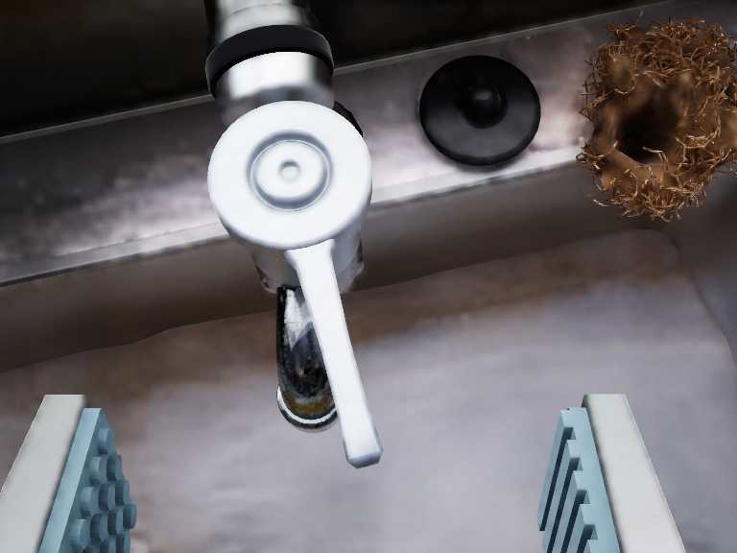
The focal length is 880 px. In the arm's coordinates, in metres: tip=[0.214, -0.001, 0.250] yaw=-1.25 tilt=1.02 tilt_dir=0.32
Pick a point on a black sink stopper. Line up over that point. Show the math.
Black sink stopper: at (473, 100)
Where the gripper would land: (365, 514)
Error right in the picture ~ 0.042 m
Error up in the picture ~ 0.145 m
Picture right, in the arm's axes = (cos(yaw), sin(yaw)) = (cos(-1.25), sin(-1.25)) = (0.315, -0.949)
Picture up, in the arm's axes = (-sin(yaw), cos(yaw)) = (0.949, 0.315)
Move = error right * picture right + error up * picture up = 0.042 * (0.315, -0.949) + 0.145 * (0.949, 0.315) = (0.151, 0.006) m
New position = tip + move = (0.214, -0.001) + (0.151, 0.006) = (0.365, 0.005) m
Distance to move = sqrt(0.151**2 + 0.006**2) = 0.151 m
Lined up to begin with (within 0.02 m)? 0.151 >= 0.02, so no
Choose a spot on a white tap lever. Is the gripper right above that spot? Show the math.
White tap lever: at (281, 203)
Where the gripper would land: (365, 514)
Error right in the picture ~ -0.012 m
Error up in the picture ~ 0.044 m
Picture right, in the arm's axes = (cos(yaw), sin(yaw)) = (cos(-1.25), sin(-1.25)) = (0.315, -0.949)
Picture up, in the arm's axes = (-sin(yaw), cos(yaw)) = (0.949, 0.315)
Move = error right * picture right + error up * picture up = -0.012 * (0.315, -0.949) + 0.044 * (0.949, 0.315) = (0.038, 0.025) m
New position = tip + move = (0.214, -0.001) + (0.038, 0.025) = (0.252, 0.024) m
Distance to move = sqrt(0.038**2 + 0.025**2) = 0.045 m
Lined up (within 0.02 m)? 0.045 >= 0.02, so no
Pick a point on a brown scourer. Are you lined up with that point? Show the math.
Brown scourer: at (671, 74)
Where the gripper would land: (365, 514)
Error right in the picture ~ 0.114 m
Error up in the picture ~ 0.153 m
Picture right, in the arm's axes = (cos(yaw), sin(yaw)) = (cos(-1.25), sin(-1.25)) = (0.315, -0.949)
Picture up, in the arm's axes = (-sin(yaw), cos(yaw)) = (0.949, 0.315)
Move = error right * picture right + error up * picture up = 0.114 * (0.315, -0.949) + 0.153 * (0.949, 0.315) = (0.181, -0.060) m
New position = tip + move = (0.214, -0.001) + (0.181, -0.060) = (0.395, -0.061) m
Distance to move = sqrt(0.181**2 + (-0.060)**2) = 0.191 m
Lined up (within 0.02 m)? 0.191 >= 0.02, so no
